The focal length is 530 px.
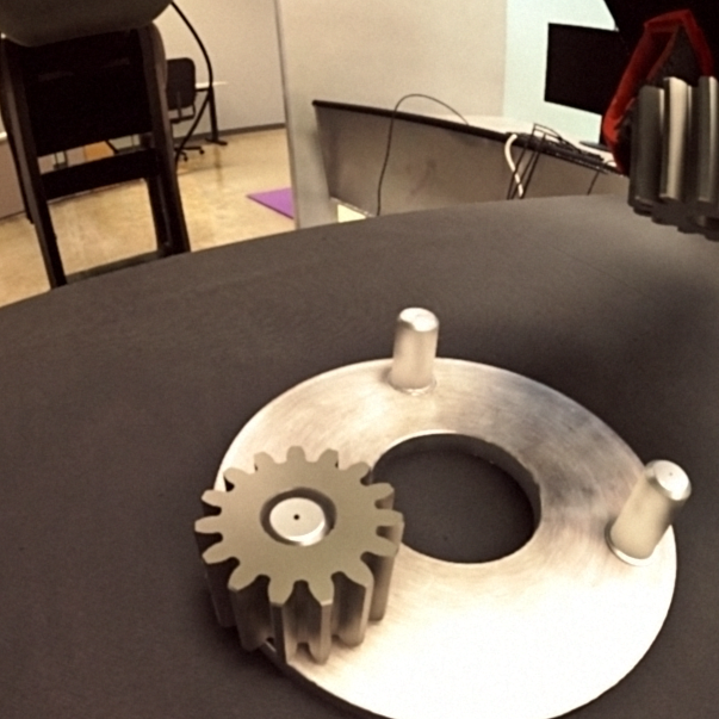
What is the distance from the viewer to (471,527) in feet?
0.472

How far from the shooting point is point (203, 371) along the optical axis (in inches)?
8.03

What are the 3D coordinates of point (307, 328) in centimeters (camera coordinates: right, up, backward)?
(-2.3, 1.4, -23.5)

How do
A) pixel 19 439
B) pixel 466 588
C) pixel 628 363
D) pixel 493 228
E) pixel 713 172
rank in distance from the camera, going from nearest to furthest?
pixel 713 172
pixel 466 588
pixel 19 439
pixel 628 363
pixel 493 228

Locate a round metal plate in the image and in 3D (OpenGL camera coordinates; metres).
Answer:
[484,661], at (0.030, -0.064, -0.101)

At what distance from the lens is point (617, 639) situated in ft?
0.345

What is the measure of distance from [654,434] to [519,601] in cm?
10.7

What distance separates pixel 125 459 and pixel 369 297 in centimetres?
14.6

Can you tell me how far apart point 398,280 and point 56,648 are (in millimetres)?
233

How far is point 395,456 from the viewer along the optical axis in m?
0.164

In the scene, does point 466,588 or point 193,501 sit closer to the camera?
point 466,588

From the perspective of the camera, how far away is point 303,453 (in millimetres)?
116

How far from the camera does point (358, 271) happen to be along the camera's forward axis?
29.1cm

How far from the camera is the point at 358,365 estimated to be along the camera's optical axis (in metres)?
0.196

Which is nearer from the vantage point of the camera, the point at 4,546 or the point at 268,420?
the point at 4,546

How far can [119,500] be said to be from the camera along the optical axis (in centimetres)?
14.4

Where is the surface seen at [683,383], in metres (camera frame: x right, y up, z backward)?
(0.151, -0.006, -0.217)

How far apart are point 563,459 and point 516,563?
0.046 metres
